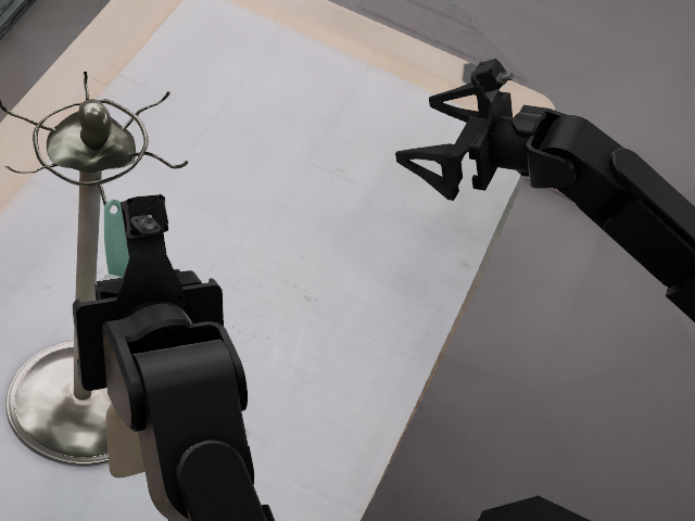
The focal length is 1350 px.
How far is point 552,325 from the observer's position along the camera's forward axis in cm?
237.2

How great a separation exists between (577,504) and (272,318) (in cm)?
85.7

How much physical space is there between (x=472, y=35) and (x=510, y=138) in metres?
1.387

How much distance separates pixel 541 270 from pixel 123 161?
146.9cm

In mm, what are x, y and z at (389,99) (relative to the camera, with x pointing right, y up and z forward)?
(54, 209, 1747)

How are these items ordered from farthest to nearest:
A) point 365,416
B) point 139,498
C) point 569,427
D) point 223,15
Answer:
1. point 569,427
2. point 223,15
3. point 365,416
4. point 139,498

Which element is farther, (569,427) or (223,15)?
(569,427)

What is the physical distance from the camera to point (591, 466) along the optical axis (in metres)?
2.204

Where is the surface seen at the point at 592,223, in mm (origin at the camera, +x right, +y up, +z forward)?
(461, 70, 2538)

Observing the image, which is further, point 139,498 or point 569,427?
point 569,427

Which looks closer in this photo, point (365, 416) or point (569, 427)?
point (365, 416)

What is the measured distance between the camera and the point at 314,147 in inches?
65.82

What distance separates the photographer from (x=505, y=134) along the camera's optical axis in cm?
146.7

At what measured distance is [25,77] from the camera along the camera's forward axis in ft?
8.241

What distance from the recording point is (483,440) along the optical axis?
7.211ft

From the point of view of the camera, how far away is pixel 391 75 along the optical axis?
1.775m

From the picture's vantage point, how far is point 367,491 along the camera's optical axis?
139.0 centimetres

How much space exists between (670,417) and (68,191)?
1191 millimetres

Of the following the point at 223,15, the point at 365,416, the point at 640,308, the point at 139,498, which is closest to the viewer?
the point at 139,498

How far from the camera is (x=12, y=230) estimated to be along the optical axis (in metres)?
1.511

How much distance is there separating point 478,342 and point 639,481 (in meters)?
0.354

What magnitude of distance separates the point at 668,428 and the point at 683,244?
3.000ft

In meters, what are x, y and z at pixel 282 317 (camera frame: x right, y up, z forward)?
(-0.072, -0.064, 1.504)
